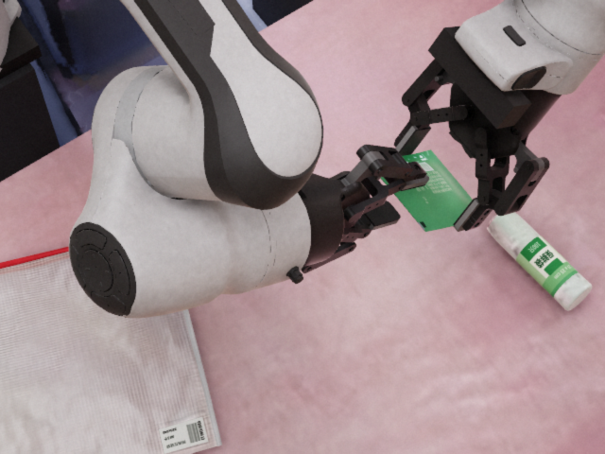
Is the spot at pixel (x=521, y=18) or is the spot at pixel (x=30, y=342) the farther one from the camera?
The spot at pixel (x=30, y=342)
Is the spot at pixel (x=480, y=60) at a shallower depth than the white green cylinder at (x=561, y=287)?
Yes
The white green cylinder at (x=561, y=287) to the spot at pixel (x=294, y=245), how far?
15.2 inches
Give the depth of the spot at pixel (x=123, y=218) relative to the camera.
38.4 inches
distance from camera to the spot at pixel (x=93, y=320)?
54.1 inches
